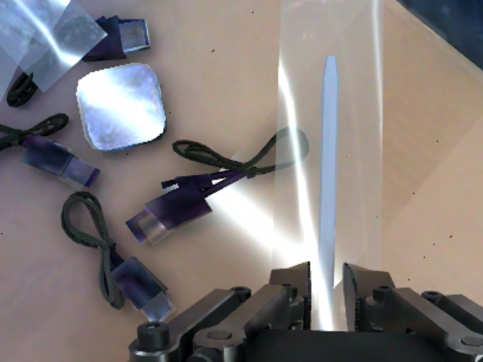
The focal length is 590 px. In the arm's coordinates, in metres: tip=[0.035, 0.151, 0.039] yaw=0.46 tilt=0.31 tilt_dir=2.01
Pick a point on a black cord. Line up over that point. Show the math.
Black cord: pixel (155, 301)
Going straight down, the gripper lands at: (320, 271)
Error right in the image ≈ -0.078 m
Error up in the image ≈ -0.016 m
Image right, in the arm's axes = (cos(yaw), sin(yaw)) = (cos(0.46), sin(0.46)) = (0.896, 0.444)
Image up, in the arm's axes = (-sin(yaw), cos(yaw)) = (-0.444, 0.896)
Move = error right · image right + error up · image up = -0.078 · (0.896, 0.444) + (-0.016) · (-0.444, 0.896) = (-0.063, -0.049) m
New position = tip + move = (0.035, 0.151) + (-0.063, -0.049) = (-0.028, 0.102) m
Distance to move = √((-0.063)² + (-0.049)²) = 0.080 m
Lined up before moving (within 0.02 m)? 0.080 ≥ 0.02, so no
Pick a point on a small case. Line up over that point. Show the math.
Small case: pixel (116, 122)
Going straight down, the gripper lands at: (320, 271)
Error right in the image ≈ -0.101 m
Error up in the image ≈ 0.069 m
Image right, in the arm's axes = (cos(yaw), sin(yaw)) = (cos(0.46), sin(0.46)) = (0.896, 0.444)
Image up, in the arm's axes = (-sin(yaw), cos(yaw)) = (-0.444, 0.896)
Move = error right · image right + error up · image up = -0.101 · (0.896, 0.444) + 0.069 · (-0.444, 0.896) = (-0.121, 0.017) m
New position = tip + move = (0.035, 0.151) + (-0.121, 0.017) = (-0.086, 0.168) m
Distance to move = √((-0.121)² + 0.017²) = 0.122 m
Lined up before moving (within 0.02 m)? 0.122 ≥ 0.02, so no
